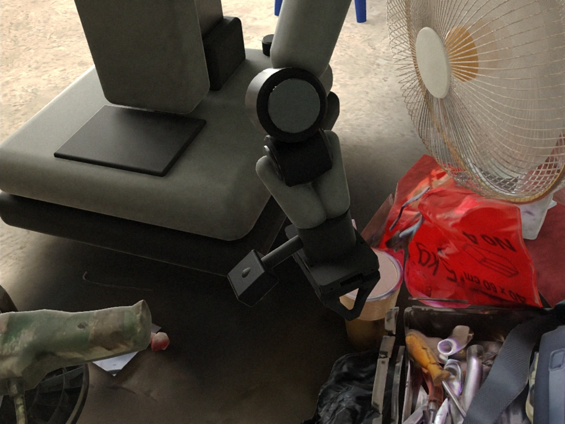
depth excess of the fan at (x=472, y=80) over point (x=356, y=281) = 93 millimetres
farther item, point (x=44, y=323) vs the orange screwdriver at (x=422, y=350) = the orange screwdriver at (x=422, y=350)
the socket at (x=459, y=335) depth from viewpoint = 746 millimetres
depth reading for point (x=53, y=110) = 1024 millimetres
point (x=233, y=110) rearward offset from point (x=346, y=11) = 477 millimetres
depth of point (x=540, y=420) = 606 millimetres
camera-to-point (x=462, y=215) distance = 684 millimetres
